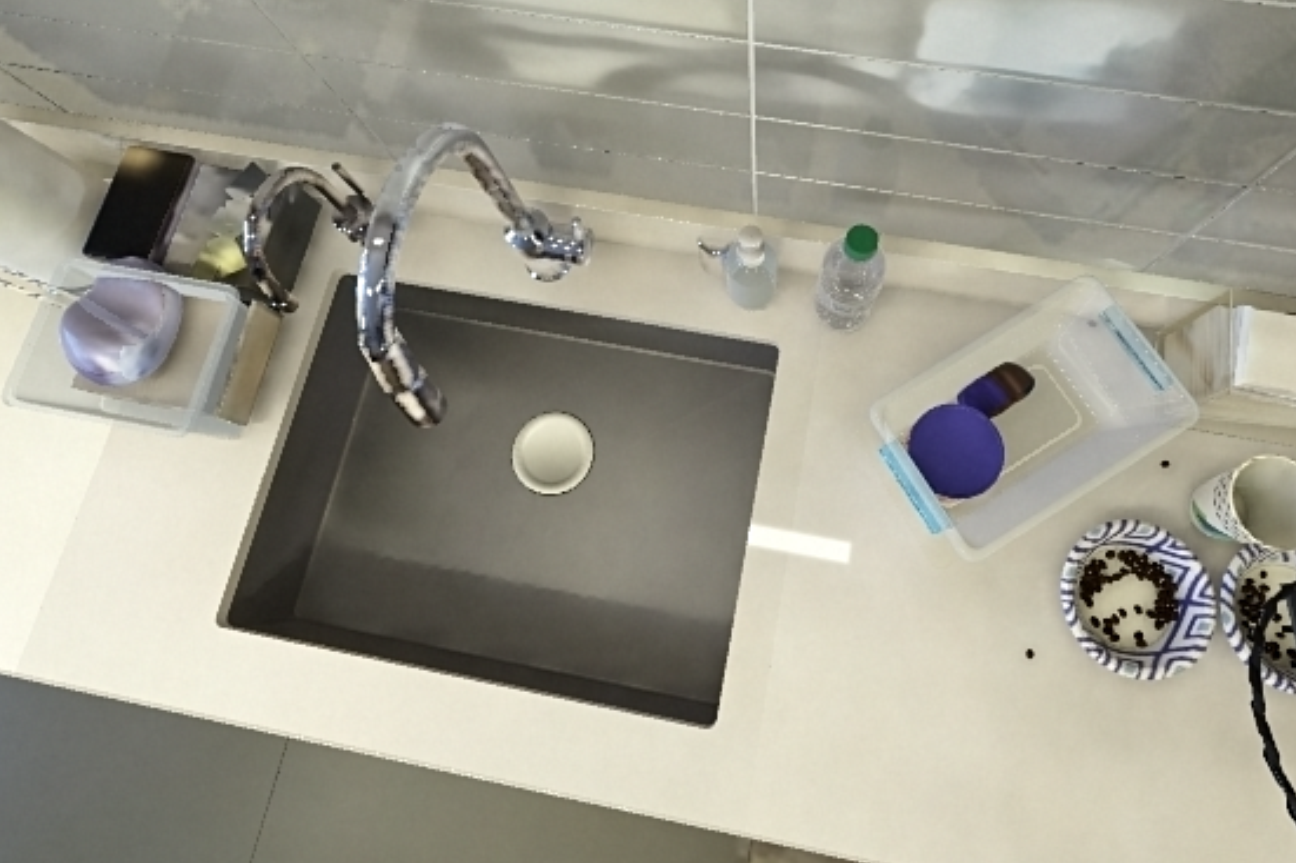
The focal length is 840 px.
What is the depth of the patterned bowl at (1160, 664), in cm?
79.2
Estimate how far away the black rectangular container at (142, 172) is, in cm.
95.6
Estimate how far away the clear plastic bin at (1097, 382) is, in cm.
84.3
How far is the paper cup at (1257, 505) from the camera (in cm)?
83.1
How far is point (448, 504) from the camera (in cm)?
107.7
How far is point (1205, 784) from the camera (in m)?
0.813
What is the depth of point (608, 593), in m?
1.038
